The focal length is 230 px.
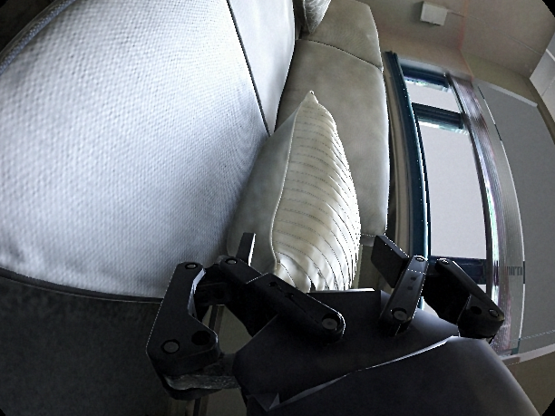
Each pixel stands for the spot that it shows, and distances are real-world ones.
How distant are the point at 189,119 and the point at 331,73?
2.882 feet

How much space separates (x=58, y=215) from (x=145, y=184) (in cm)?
5.2

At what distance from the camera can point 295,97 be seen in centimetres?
74.9

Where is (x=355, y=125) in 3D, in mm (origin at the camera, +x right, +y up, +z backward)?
(270, 286, -748)

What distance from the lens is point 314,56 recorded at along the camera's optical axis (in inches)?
33.41

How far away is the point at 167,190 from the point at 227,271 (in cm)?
6.5

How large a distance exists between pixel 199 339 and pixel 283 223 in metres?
0.132

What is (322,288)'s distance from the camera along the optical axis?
0.186 m

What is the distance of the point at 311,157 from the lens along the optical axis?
0.243 metres

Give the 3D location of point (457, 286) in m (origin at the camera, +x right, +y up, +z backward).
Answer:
(0.091, -0.040, -0.089)

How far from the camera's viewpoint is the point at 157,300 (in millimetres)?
134

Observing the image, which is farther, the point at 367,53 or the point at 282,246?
the point at 367,53

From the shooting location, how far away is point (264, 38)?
0.444 metres

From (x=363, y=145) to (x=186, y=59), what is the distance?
713mm

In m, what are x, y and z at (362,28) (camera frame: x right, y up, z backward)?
(0.510, 1.067, -1.042)

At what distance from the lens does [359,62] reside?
2.987ft

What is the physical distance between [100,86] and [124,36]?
29mm

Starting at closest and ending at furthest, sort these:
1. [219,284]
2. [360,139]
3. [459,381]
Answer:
[459,381]
[219,284]
[360,139]

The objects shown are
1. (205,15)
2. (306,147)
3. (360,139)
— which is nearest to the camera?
(205,15)

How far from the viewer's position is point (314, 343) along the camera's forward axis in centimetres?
6.5

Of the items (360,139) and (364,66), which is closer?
(360,139)

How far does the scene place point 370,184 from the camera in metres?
0.703

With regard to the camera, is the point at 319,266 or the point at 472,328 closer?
the point at 472,328
